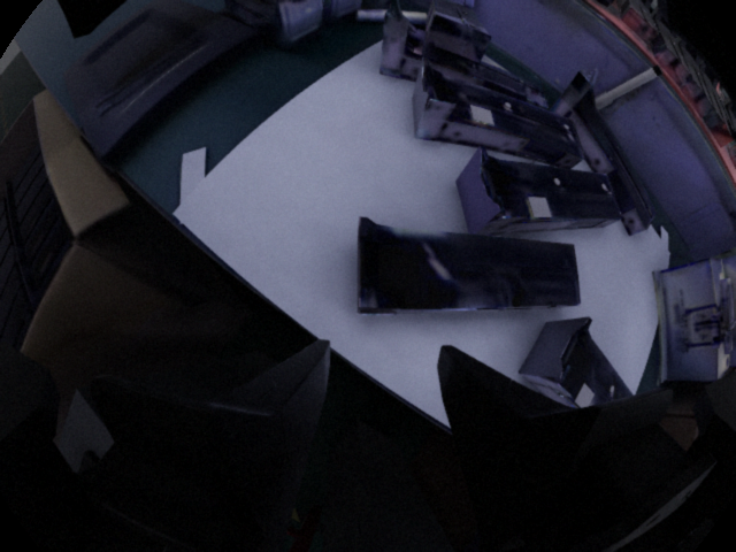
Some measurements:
Query: The dark tray at <107, 109> vs pixel <642, 250>, which is nearer the lens?
A) the dark tray at <107, 109>
B) pixel <642, 250>
Result: A
Query: How much distance separates the camera from pixel <536, 91>?
A) 5.5 inches
B) 3.7 inches
C) 8.1 inches
Result: C
Query: What's the z-distance of pixel <293, 240> from the camera?
A) 7.2 inches
B) 15.1 inches
Result: A
Query: how far is it pixel <536, 91> to the dark tray at <107, 109>
A) 4.8 inches
B) 16.1 inches
C) 2.6 inches
D) 8.8 inches
Result: B
Query: Straight-line distance, pixel <688, 294> to pixel <642, 250>?
A) 2.9 inches
B) 6.4 inches
Result: A
Query: If I'm looking through this camera, how far away is pixel <641, 385>?
A) 4.8 inches
B) 7.6 inches
Result: B
